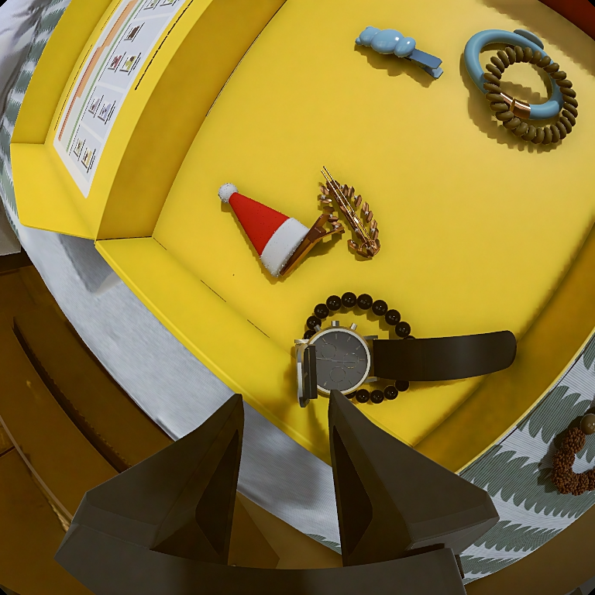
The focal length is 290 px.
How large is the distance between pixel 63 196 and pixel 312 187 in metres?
0.213

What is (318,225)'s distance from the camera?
15.1cm

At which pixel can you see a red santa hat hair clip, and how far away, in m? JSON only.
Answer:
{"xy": [265, 228], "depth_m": 0.159}

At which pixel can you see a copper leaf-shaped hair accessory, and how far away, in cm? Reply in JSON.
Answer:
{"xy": [346, 190], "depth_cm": 14.9}

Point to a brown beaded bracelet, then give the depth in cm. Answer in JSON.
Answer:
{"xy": [574, 442], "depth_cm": 11.9}

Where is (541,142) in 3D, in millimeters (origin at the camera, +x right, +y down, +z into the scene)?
(136, -86, 101)

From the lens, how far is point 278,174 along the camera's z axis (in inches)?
6.52

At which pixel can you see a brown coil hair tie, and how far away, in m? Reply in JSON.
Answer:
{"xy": [494, 88], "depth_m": 0.095}

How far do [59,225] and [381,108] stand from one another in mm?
226

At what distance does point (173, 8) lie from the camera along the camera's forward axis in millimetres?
114

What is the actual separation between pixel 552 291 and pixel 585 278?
0.090ft

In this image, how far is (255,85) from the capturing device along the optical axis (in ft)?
0.518

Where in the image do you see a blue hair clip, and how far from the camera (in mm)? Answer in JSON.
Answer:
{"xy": [375, 39], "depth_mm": 115}

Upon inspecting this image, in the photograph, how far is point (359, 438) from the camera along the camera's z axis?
0.066m

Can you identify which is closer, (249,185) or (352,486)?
(352,486)

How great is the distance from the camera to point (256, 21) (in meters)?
0.135

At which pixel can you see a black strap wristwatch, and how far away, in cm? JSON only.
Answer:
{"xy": [421, 361], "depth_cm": 12.6}

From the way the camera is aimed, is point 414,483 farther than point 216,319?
No

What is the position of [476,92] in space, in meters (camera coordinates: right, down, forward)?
(0.103, -0.118, 0.112)

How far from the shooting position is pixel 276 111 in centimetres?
15.7

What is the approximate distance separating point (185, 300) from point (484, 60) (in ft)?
0.797

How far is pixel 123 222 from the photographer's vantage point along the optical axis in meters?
0.178

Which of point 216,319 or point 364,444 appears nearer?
point 364,444
